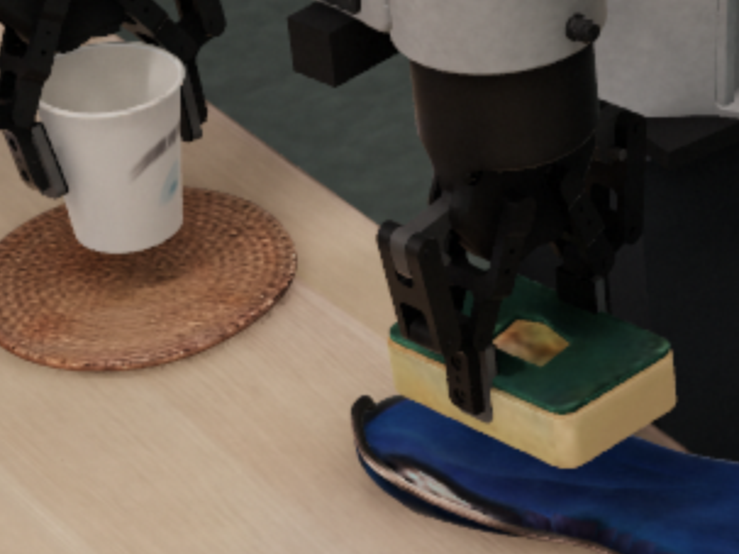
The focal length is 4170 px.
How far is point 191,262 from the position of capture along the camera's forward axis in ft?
6.579

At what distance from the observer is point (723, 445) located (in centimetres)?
216.1

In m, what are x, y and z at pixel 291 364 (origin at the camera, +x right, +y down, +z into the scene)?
(-0.036, 0.041, 1.930)

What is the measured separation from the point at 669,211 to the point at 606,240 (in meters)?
0.320

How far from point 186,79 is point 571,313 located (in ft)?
0.937

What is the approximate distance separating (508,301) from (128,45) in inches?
11.27

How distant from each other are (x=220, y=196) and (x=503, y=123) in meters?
0.411

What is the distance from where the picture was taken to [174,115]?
1945 mm

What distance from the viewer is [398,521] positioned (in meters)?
1.818

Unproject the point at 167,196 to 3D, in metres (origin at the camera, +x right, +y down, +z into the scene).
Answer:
(-0.095, -0.038, 1.963)

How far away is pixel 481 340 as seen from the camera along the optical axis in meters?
1.716

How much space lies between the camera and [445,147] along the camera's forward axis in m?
1.681

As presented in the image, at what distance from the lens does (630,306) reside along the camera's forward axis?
2109mm

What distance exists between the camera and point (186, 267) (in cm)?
200.2
